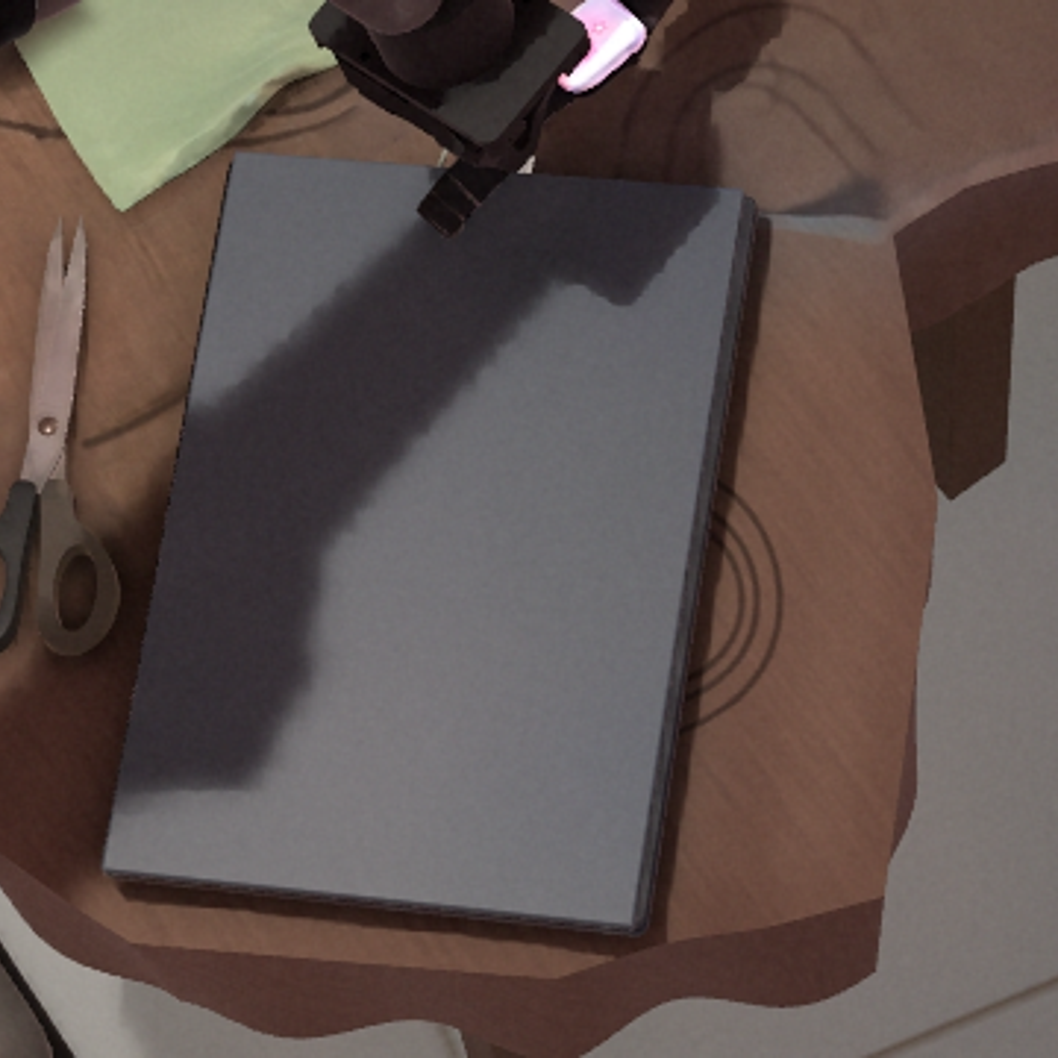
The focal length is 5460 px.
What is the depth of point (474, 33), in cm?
216.1
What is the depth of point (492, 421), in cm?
228.2
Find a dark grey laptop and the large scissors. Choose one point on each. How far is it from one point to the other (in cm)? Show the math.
Dark grey laptop: at (486, 427), depth ~ 228.1 cm
Large scissors: at (24, 498), depth ~ 232.3 cm
Difference in the image plane ~ 19.7 cm
Depth difference = 232.3 - 228.1 = 4.2 cm
Distance = sqrt(difference in the image plane**2 + depth difference**2) = sqrt(19.7**2 + 4.2**2) = 20.1 cm
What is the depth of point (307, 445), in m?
2.295
